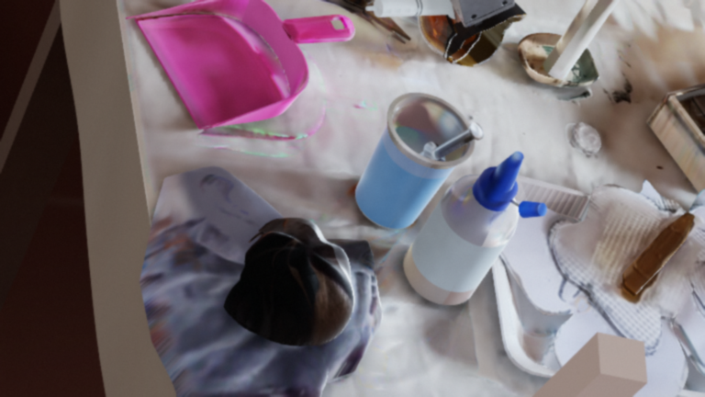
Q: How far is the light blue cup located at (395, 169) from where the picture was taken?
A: 164 centimetres.
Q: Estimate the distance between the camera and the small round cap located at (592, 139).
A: 185 centimetres.
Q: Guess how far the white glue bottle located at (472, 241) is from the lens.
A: 160 centimetres.
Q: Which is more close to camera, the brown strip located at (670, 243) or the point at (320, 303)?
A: The point at (320, 303).
